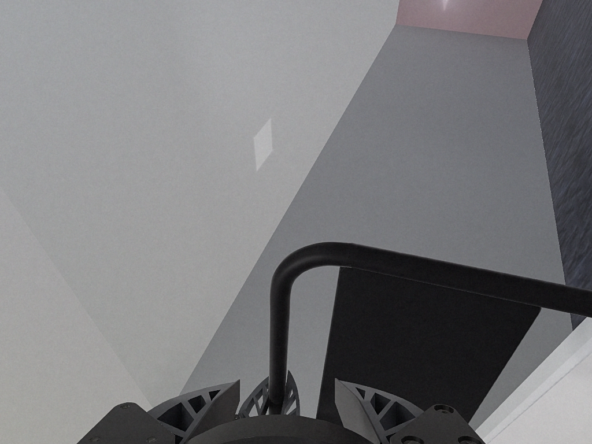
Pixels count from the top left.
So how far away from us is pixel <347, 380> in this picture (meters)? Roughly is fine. About 0.33 m.
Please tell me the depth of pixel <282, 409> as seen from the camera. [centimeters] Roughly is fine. About 38 cm.
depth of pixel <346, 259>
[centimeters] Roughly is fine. About 25 cm.
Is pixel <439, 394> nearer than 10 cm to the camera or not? No.
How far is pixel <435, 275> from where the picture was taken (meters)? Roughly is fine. About 0.24 m.
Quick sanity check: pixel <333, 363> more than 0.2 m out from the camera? Yes.
